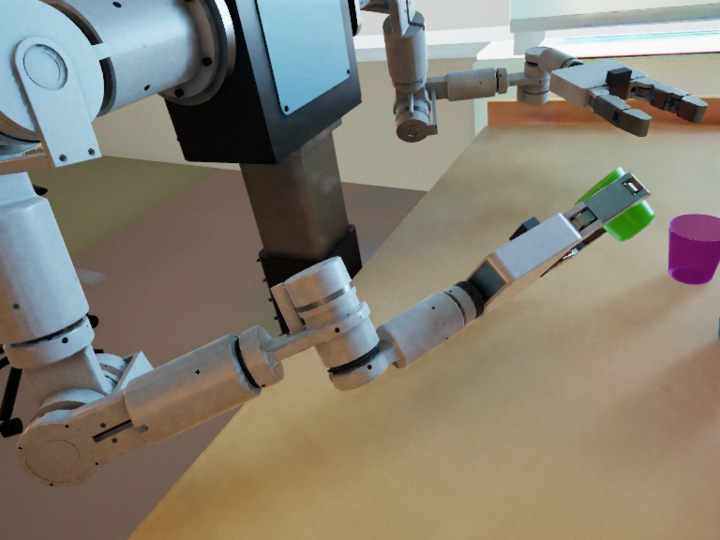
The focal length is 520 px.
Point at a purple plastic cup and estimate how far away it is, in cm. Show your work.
Position in the image: (701, 234)
Edge pixels: (694, 213), (694, 284)
Size in pixels = 284 - 213 = 71 px
True size ~ 10.5 cm
Depth = focal length * true size / size in pixels = 520 * 10.5 / 71 = 76.9 cm
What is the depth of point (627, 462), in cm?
53.5
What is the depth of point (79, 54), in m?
0.431
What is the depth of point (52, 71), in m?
0.412
